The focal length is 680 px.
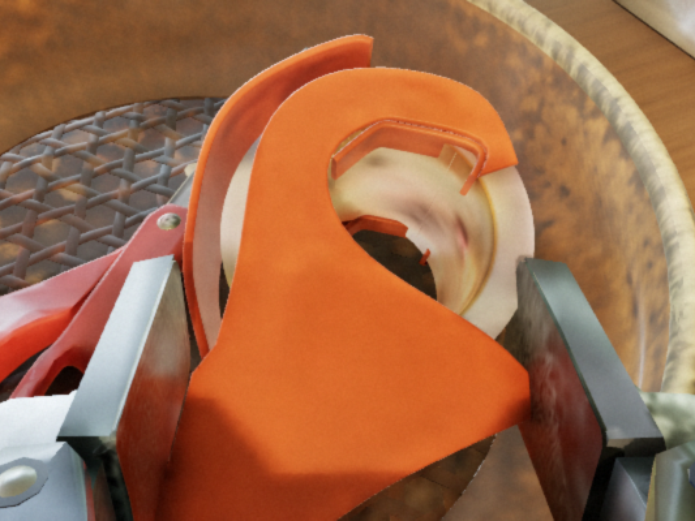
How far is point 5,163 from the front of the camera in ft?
0.754

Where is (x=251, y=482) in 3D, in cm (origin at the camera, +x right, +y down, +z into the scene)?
(-1.3, 3.1, 9.5)

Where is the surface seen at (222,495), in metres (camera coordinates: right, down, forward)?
(-0.017, 0.033, 0.094)

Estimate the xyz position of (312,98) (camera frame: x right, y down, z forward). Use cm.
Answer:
(-0.6, -2.6, 10.9)

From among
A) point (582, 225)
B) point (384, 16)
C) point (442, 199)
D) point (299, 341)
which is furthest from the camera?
point (384, 16)

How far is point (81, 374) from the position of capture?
18.1 centimetres

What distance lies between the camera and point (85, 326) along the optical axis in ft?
0.549

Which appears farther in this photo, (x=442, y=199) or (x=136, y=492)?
(x=442, y=199)

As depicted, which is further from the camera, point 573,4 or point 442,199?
point 573,4

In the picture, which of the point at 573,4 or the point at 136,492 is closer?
the point at 136,492

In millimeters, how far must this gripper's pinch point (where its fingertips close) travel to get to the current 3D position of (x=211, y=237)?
38

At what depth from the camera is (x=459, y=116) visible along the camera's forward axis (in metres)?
0.109

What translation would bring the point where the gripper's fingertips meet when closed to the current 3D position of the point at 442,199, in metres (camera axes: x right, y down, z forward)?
(0.018, -0.018, 0.018)

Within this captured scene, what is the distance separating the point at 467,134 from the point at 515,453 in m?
0.089

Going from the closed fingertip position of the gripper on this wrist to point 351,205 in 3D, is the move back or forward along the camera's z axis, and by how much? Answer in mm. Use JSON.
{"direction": "forward", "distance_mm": 41}

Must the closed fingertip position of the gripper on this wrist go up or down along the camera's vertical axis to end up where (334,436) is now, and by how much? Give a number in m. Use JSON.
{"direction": "down", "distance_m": 0.018}

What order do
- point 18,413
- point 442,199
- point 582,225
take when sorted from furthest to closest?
1. point 582,225
2. point 442,199
3. point 18,413

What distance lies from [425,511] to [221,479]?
7.9 centimetres

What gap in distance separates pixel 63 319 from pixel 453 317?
0.363ft

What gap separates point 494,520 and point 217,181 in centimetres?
9.5

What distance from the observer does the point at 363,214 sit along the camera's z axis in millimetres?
160

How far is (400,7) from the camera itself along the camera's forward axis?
233 mm

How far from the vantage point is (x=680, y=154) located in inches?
9.95

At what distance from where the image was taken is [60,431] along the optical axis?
0.237 ft

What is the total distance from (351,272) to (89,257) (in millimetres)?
132

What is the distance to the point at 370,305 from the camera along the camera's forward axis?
0.332 feet

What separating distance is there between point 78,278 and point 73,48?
111 millimetres
